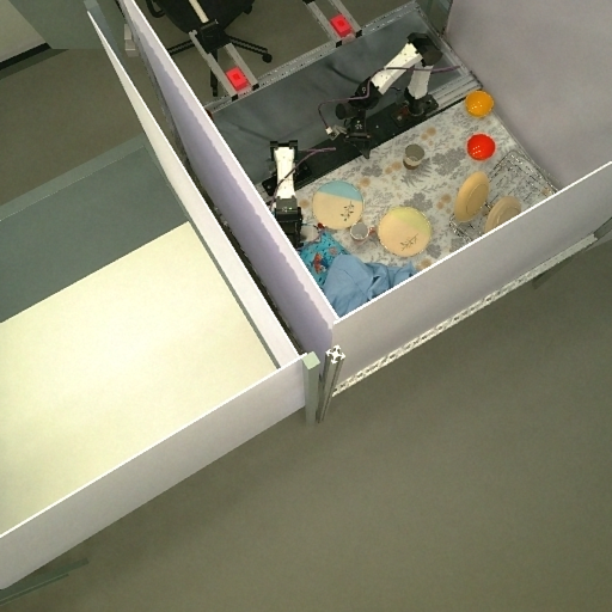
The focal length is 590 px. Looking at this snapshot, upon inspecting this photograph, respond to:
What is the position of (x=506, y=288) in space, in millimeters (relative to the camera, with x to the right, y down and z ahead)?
(777, -67, 2271)

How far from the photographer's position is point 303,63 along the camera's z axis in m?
2.505

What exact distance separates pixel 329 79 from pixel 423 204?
27.07 inches

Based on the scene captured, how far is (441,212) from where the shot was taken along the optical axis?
2.297 m

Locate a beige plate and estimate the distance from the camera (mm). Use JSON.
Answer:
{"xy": [399, 239], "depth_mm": 2258}

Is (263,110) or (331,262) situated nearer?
(331,262)

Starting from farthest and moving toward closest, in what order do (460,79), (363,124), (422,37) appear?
(460,79)
(363,124)
(422,37)

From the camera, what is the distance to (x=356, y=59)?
2498mm

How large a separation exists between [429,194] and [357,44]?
2.486 ft

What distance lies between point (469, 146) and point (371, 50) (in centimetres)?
61.1

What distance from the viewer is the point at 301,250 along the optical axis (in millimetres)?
2215

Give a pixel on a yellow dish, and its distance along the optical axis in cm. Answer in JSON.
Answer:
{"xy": [478, 195], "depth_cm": 217.9}

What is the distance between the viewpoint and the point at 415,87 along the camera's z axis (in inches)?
87.59

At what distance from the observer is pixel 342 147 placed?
237.9cm

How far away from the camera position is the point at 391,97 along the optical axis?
2.447m

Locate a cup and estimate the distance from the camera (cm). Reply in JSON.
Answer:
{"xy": [412, 151], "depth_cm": 232.9}

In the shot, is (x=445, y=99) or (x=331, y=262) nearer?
(x=331, y=262)

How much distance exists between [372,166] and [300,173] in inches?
11.43

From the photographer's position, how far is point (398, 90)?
2428 mm

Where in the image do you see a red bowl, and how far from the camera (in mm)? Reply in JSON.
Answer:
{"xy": [484, 146], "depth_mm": 2356}

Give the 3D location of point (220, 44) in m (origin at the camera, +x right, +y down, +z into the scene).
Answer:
(-0.361, -1.104, 2.474)
